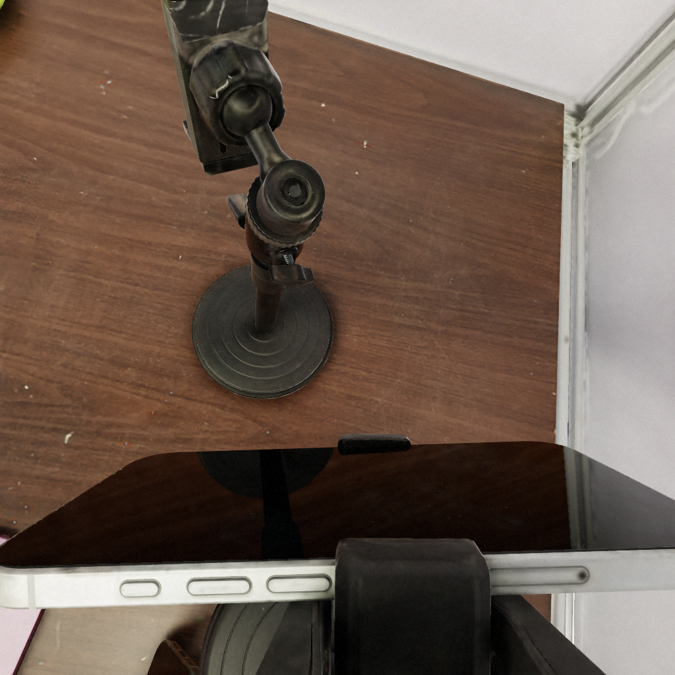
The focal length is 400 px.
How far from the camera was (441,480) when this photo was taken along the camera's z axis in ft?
0.348

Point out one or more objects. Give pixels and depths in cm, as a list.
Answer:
- black round base stand [236,332]: 30.9 cm

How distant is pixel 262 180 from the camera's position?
0.127 metres

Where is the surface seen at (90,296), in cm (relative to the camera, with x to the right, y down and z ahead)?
(-19.8, -3.3, 31.8)

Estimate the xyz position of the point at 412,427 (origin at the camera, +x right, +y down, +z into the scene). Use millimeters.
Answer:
(64, 76, 335)

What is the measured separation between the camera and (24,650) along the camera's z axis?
0.251 m

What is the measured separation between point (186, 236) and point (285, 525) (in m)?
0.313

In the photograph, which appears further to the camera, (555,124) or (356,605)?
(555,124)

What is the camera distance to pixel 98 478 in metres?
0.287

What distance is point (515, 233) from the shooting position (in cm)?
40.3

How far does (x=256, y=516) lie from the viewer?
0.089 metres

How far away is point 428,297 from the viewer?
36.8cm

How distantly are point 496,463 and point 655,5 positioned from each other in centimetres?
52.2

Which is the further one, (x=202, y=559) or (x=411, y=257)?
(x=411, y=257)

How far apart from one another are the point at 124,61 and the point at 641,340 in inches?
21.85

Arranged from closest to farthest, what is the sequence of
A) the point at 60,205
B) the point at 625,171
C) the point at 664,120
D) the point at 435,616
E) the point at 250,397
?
the point at 435,616, the point at 250,397, the point at 60,205, the point at 664,120, the point at 625,171

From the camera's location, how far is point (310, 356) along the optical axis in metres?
0.318

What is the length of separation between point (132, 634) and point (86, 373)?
0.184 metres
